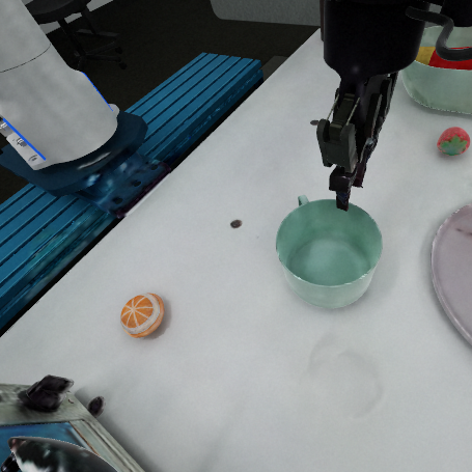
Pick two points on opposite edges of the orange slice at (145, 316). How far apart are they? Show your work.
Real span ≈ 5.3 cm
Opposite edges: (129, 300), (156, 328)
Span in pixels = √((156 - 129)² + (328 - 300)²) = 39 px
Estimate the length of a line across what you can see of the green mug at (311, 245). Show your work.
Real span ≈ 12.5 cm
Opposite edges: (277, 232), (374, 271)
Span in pixels = √((374 - 277)² + (271 - 232)²) = 105 px
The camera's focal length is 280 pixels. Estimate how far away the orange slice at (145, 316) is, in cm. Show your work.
Depth = focal length × real span / span in pixels = 280 × 5.3 / 39 = 38.1 cm
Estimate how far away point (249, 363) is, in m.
0.352
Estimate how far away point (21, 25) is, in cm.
37.1
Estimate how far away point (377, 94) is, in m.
0.238
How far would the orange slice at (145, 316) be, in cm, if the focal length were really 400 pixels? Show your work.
Depth = focal length × real span / span in pixels = 400 × 5.3 / 39 = 54.4 cm
